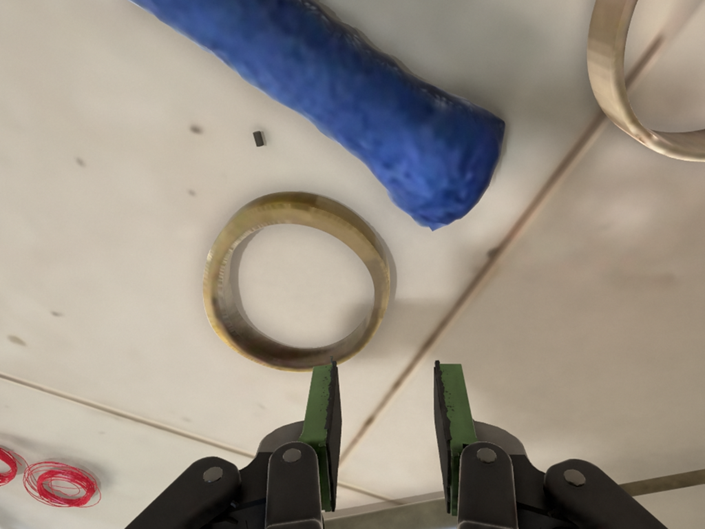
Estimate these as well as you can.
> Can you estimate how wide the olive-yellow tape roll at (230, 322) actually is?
roughly 80 millimetres
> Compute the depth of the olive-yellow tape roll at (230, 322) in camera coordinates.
About 214 millimetres from the camera.
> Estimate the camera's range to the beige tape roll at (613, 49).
Depth: 135 millimetres.
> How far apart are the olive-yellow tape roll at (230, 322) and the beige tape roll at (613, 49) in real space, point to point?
Somewhere around 178 millimetres.
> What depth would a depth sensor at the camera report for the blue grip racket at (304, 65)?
Somewhere near 137 millimetres.
